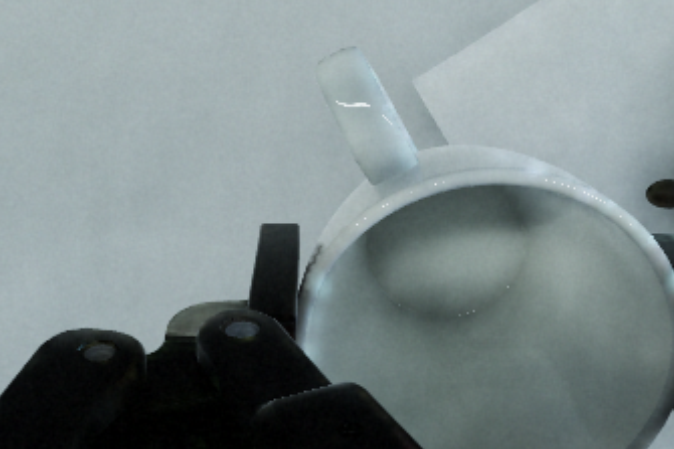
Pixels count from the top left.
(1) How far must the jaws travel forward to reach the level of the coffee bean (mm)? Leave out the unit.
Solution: 68
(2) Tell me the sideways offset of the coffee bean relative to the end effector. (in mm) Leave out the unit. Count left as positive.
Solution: -68
